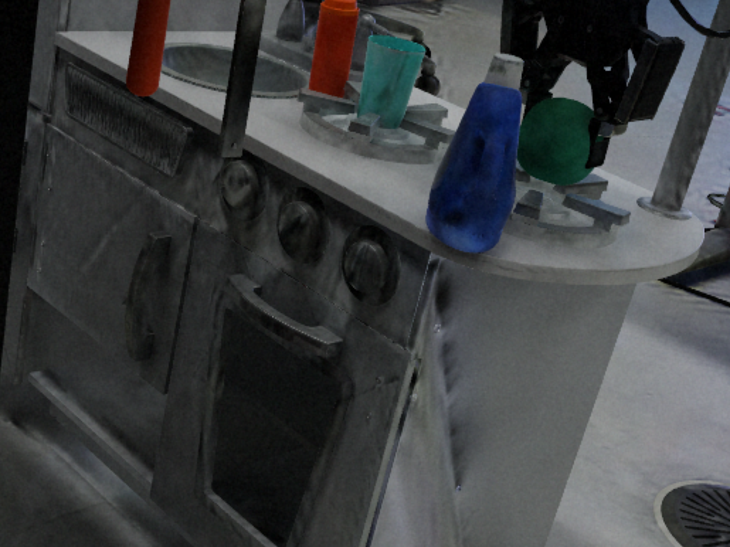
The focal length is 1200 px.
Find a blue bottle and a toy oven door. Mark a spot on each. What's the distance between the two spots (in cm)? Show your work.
Blue bottle: at (491, 141), depth: about 77.3 cm
Toy oven door: at (228, 469), depth: about 105.6 cm
Difference in the image plane: about 31.0 cm
Depth difference = 105.6 - 77.3 = 28.3 cm
Straight-line distance = sqrt(difference in the image plane^2 + depth difference^2) = sqrt(31.0^2 + 28.3^2) = 42.0 cm
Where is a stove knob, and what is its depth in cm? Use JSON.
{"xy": [370, 269], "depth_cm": 86.9}
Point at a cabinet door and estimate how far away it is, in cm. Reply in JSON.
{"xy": [107, 244], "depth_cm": 112.6}
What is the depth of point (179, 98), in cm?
101.0
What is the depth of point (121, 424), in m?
1.240
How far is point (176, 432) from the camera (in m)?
1.092
